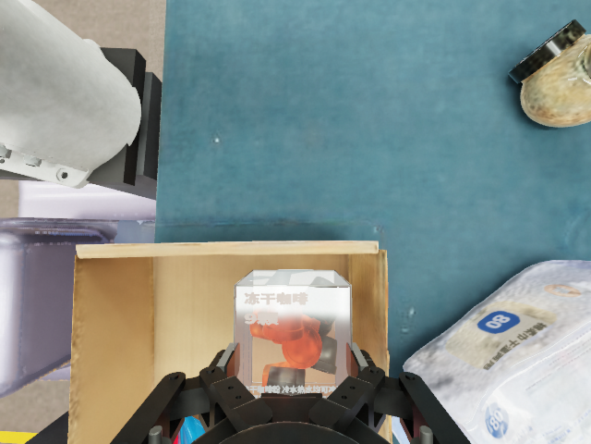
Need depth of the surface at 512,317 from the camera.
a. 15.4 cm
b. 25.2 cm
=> b.
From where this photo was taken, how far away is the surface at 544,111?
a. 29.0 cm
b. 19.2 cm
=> a.
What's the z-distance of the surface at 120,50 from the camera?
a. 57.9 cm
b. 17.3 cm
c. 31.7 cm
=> c.
